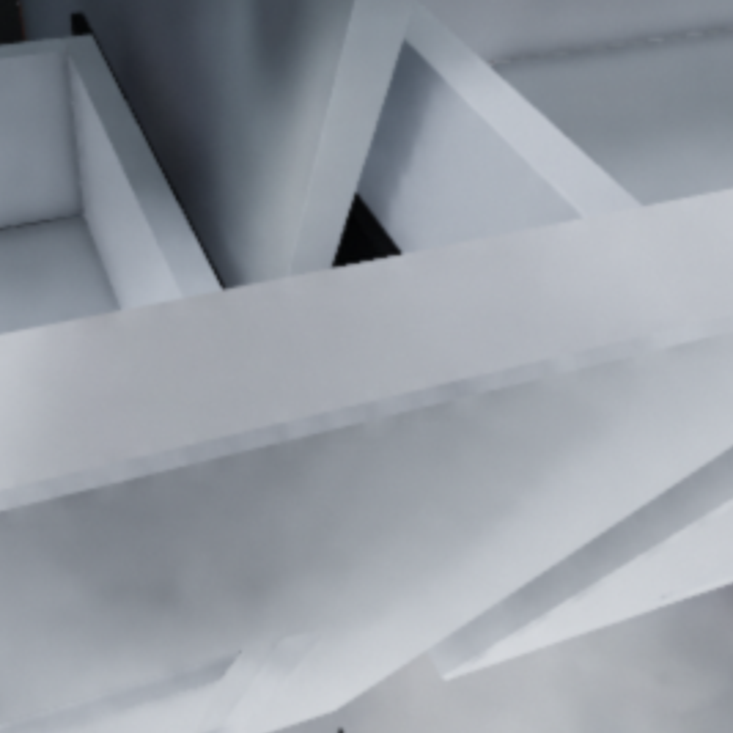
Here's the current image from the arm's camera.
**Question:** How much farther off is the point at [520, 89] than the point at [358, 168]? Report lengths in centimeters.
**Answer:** 24.1 cm

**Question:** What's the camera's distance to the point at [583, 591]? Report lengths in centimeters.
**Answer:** 13.5 cm

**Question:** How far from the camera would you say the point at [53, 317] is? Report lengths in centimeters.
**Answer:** 28.7 cm

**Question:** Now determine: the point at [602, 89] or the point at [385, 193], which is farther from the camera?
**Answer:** the point at [602, 89]

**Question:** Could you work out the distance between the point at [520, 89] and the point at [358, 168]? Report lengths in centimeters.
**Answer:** 26.7 cm

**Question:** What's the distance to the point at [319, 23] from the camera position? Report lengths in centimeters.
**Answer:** 16.7 cm

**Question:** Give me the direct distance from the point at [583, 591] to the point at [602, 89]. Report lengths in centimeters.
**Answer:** 36.8 cm

